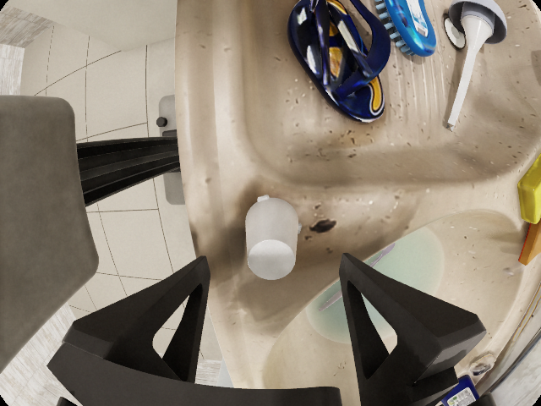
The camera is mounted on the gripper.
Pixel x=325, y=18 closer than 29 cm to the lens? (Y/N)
Y
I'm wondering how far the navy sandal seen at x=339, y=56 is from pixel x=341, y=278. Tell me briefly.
Approximately 17.7 cm.
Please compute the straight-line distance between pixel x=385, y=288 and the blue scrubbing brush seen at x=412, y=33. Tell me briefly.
~23.0 cm
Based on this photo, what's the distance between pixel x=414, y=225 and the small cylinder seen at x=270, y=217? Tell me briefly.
Around 12.2 cm.
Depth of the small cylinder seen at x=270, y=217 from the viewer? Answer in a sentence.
It's roughly 12.8 cm from the lens.
